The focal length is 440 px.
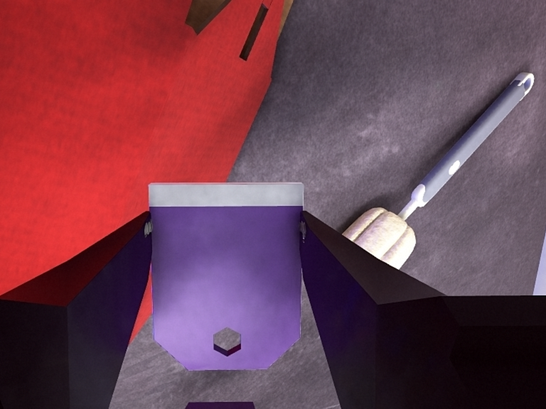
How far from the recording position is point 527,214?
0.56 m

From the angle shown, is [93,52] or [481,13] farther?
[481,13]

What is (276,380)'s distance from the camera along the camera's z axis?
0.45m

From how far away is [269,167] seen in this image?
1.056 feet

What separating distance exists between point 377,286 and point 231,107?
0.18 m

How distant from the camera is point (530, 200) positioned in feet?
1.80

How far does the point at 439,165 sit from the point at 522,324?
357 millimetres

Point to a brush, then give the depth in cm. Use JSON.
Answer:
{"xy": [384, 224], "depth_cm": 36.4}

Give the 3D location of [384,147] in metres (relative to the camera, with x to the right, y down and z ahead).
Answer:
(0.093, -0.048, 0.376)

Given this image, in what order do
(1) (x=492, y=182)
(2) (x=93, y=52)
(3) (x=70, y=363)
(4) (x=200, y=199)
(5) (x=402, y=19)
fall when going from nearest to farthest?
(3) (x=70, y=363), (4) (x=200, y=199), (2) (x=93, y=52), (5) (x=402, y=19), (1) (x=492, y=182)

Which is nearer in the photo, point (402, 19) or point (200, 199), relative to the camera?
point (200, 199)

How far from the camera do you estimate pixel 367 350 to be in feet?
0.30

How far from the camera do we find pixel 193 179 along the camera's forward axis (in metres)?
0.25

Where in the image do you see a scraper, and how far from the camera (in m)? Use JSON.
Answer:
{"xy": [219, 269], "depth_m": 0.137}

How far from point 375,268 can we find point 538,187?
53.4cm

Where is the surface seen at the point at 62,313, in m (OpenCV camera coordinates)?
(-0.039, 0.020, 0.079)

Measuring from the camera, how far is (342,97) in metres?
0.33

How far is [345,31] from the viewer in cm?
30.5

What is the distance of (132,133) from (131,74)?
24 mm
